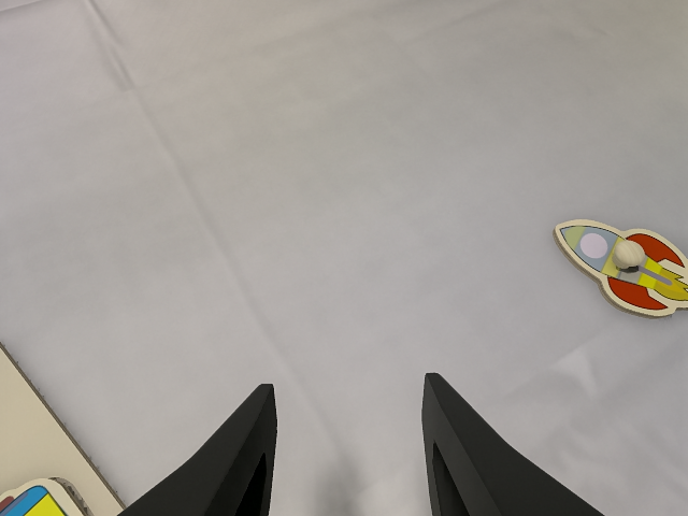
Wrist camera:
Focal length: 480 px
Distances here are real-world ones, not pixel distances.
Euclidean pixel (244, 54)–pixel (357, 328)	7.3in
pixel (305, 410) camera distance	7.4in
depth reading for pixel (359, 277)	8.5in
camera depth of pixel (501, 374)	7.7in
